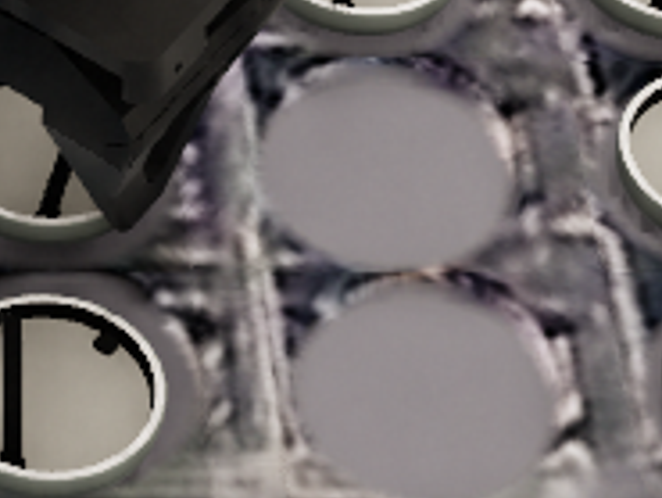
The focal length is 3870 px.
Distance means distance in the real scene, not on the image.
Could you work out the distance between point (331,62) and point (656,134)? Round it. Tell me briefly.
Best guess: 3 in.
What's the as-the-crow-flies distance from point (538,334) to point (191,485)? Round it. Tell me briefly.
Somewhere around 3 in.
What's the range from the camera to point (191,485)? Round it. Answer in a sentence.
It's 31 in away.
Please tell me the depth of point (538,334) as seen from the camera. Round it. Answer in a sentence.
I'd estimate 32 in.
Could you estimate how far point (331,62) is from the camera? Round it. Answer in a sentence.
Its depth is about 34 in.
Quick check: how far is point (91,496) from point (1,94)? Round it. Answer in a sentence.
I get 4 in.
